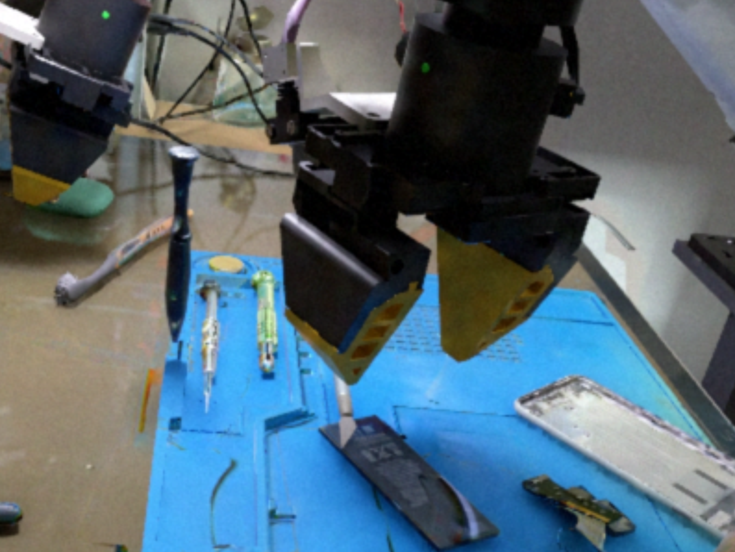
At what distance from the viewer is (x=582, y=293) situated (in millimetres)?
671

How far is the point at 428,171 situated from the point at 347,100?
60 mm

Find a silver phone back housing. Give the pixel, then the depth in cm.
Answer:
(595, 414), 51.4 cm

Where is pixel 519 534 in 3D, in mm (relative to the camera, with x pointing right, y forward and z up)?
(68, 410, -116)

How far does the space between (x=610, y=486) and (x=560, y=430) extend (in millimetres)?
45

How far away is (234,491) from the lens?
15.66 inches

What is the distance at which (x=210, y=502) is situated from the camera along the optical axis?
0.39 meters

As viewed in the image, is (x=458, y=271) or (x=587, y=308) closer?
(x=458, y=271)

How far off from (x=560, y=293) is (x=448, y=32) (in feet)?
1.24

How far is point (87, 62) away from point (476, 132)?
0.951 ft

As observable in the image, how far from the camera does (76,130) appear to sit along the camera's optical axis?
1.743ft

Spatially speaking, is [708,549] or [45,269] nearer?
[708,549]

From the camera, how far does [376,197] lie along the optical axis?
329 mm

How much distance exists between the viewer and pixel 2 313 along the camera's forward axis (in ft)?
1.67

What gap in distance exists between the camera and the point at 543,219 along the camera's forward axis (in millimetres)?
351

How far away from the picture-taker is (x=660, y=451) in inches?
19.31

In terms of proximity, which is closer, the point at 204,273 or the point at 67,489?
the point at 67,489

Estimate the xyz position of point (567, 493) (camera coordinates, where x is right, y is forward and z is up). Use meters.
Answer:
(0.093, 0.429, -0.102)
